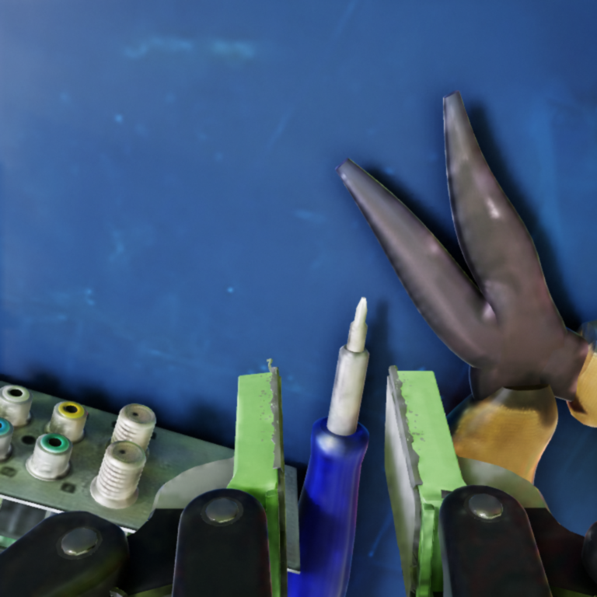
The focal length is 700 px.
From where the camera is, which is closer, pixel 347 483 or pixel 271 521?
pixel 271 521

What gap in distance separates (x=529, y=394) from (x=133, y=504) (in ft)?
0.331

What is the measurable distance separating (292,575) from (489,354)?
0.277ft

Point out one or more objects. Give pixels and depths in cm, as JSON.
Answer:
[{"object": "blue handled screwdriver", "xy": [341, 455], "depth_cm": 18.1}]

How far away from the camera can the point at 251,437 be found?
0.376 ft

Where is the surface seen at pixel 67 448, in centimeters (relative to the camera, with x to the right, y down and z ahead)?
(-5.3, 3.5, 16.0)

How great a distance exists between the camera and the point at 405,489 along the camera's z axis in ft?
0.367

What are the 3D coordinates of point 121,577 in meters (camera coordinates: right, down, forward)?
(-0.022, 0.035, 0.088)

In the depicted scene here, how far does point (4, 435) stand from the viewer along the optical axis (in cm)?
15.7

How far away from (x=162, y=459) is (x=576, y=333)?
11.1 centimetres

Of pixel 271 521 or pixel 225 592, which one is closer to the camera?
pixel 225 592

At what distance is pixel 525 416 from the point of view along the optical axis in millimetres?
178

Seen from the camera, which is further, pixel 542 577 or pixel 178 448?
pixel 178 448

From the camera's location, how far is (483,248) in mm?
164

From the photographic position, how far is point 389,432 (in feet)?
0.436

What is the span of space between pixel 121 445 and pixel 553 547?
3.95 inches

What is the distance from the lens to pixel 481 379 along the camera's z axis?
0.178 m

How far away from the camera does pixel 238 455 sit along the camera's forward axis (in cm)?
11.0
